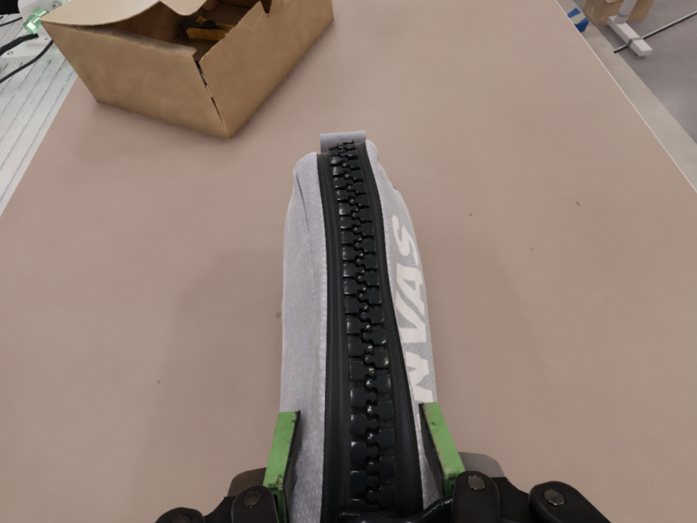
In this picture, how far from the camera is the yellow utility knife near 211,28? Answer in centimeters. Reply in plain English. Answer: The camera depth at the yellow utility knife near 211,28 is 46.5 cm.
Estimate the camera's range to the surface at 447,46. Answer in centimeters. Reply in plain English. Answer: The depth of the surface at 447,46 is 43.3 cm.
I'd like to know which is nearer the camera: the surface at 76,27 or the surface at 336,368. Reply in plain English. Answer: Of the surface at 76,27 and the surface at 336,368, the shallower in depth is the surface at 336,368.
How far do you reckon the surface at 76,27 is from the yellow utility knife near 211,28? Answer in centimeters. Reply in plain English. Answer: Measured point to point, the surface at 76,27 and the yellow utility knife near 211,28 are 17.0 cm apart.
Estimate the camera's range to the surface at 197,52. Answer in centimeters. Reply in plain English. Answer: The distance between the camera and the surface at 197,52 comes out to 46.3 cm.
If I'm looking through this camera, how far away is the surface at 84,178? Answer in centimeters. Reply in plain English. Answer: From where the picture was taken, the surface at 84,178 is about 35.5 cm away.
Which has the larger distance to the camera, the surface at 348,339 or the surface at 357,6? Reply in plain English. Answer: Of the surface at 348,339 and the surface at 357,6, the more remote from the camera is the surface at 357,6.
What is the true 3D distance from the surface at 197,52 to the surface at 348,339? Answer in centimeters. Reply in plain English. Answer: As the crow flies, the surface at 197,52 to the surface at 348,339 is 47.7 cm.
